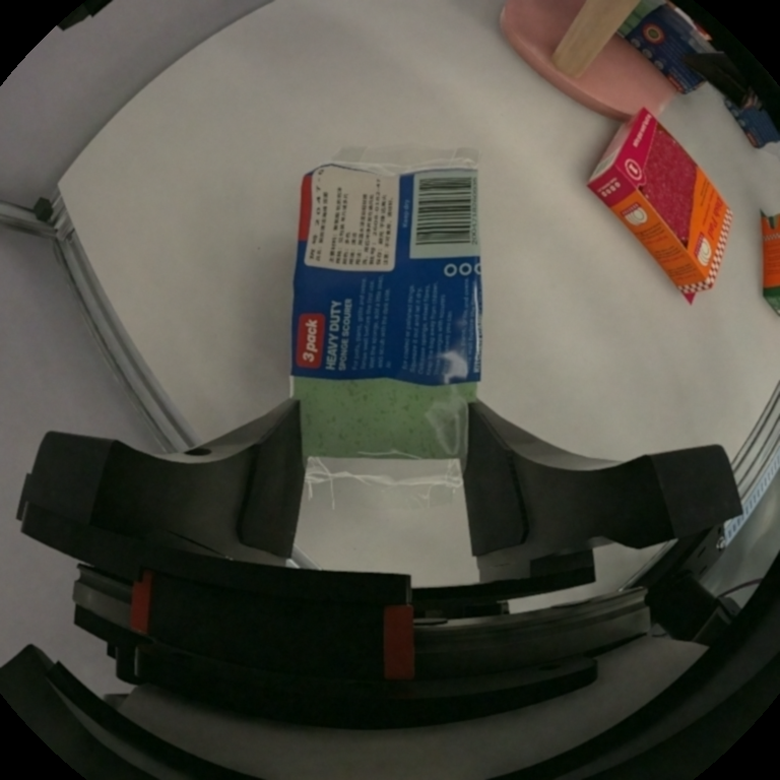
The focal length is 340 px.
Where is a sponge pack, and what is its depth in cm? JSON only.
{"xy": [406, 450], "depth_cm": 12.8}
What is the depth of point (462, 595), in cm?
6.9
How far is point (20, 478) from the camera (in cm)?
11.5
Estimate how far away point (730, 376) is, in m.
0.23
